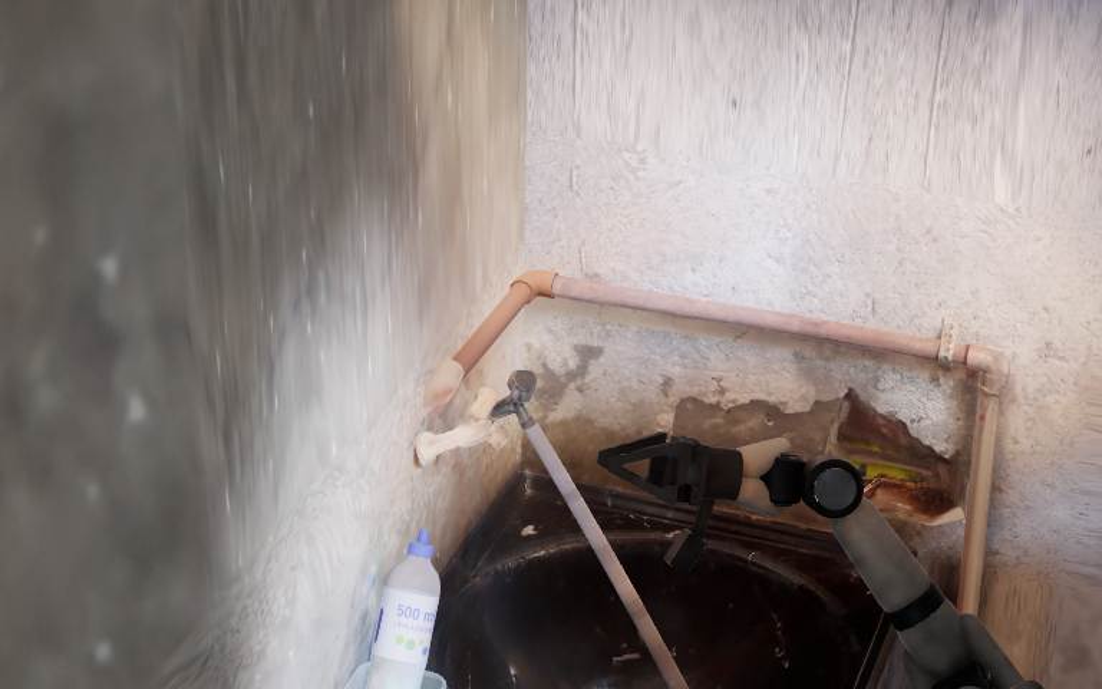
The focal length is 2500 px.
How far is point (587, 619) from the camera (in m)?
3.016
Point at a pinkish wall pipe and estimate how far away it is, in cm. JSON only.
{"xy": [710, 306], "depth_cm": 288.8}
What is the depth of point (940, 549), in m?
2.961
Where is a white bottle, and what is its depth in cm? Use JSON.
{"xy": [396, 648], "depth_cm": 259.0}
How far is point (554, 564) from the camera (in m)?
2.995
